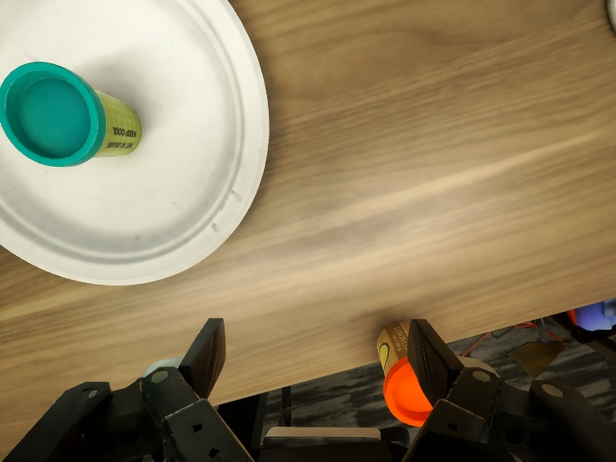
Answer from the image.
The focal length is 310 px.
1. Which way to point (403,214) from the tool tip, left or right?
right
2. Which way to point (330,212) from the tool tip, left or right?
right
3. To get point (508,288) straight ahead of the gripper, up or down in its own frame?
down
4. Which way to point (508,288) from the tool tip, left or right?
right
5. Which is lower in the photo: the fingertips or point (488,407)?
point (488,407)
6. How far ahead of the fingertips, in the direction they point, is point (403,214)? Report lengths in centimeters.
8.1 centimeters
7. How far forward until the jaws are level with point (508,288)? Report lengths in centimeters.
8.1 centimeters
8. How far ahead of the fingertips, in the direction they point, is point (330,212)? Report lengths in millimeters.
81 millimeters
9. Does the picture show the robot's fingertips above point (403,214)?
no
